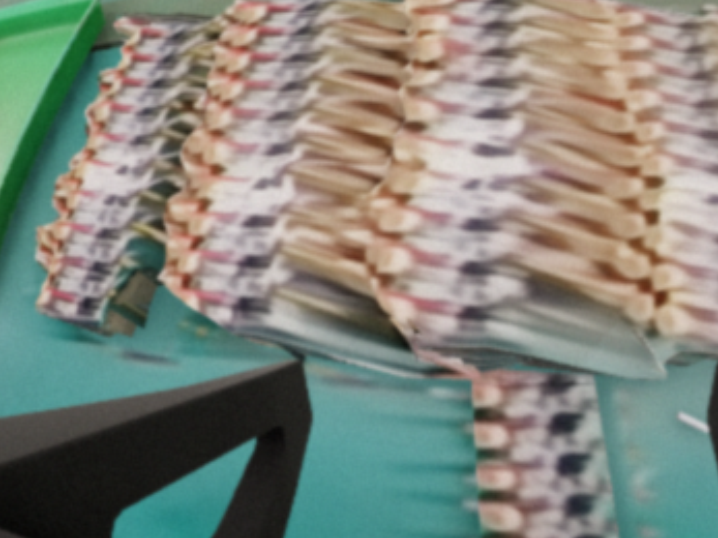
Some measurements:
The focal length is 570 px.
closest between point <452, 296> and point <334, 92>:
point <452, 296>
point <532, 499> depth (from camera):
18 centimetres
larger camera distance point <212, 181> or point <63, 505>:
point <212, 181>
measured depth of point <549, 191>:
20 centimetres
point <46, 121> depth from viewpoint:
32 centimetres
